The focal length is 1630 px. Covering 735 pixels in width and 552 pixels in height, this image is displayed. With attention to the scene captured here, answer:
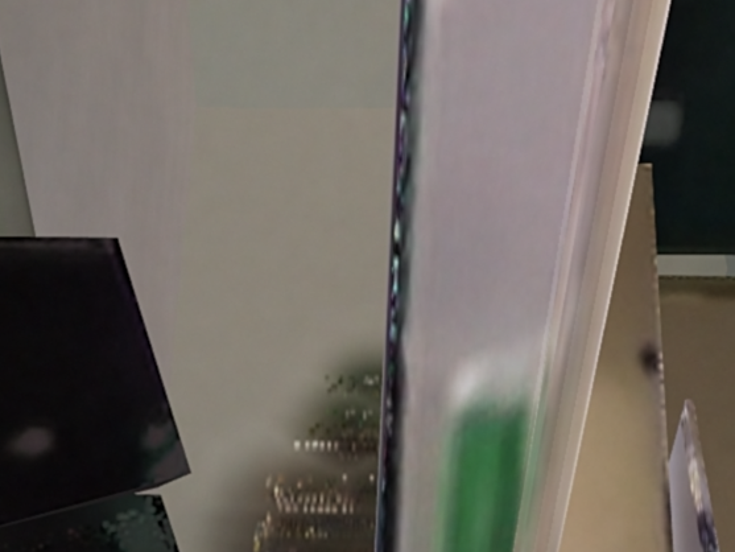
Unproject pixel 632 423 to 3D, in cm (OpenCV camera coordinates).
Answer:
(13.1, 7.2, 81.6)

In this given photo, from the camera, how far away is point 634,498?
2.655 ft

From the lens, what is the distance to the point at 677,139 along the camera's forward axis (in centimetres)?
120.5

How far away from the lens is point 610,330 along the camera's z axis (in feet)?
2.706

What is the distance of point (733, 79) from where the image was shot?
1.205 metres

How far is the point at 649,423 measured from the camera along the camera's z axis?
2.679ft

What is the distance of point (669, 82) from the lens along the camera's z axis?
1204 mm

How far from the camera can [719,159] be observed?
1.205 meters

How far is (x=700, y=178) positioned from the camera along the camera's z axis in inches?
47.44

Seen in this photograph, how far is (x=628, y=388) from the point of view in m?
0.819
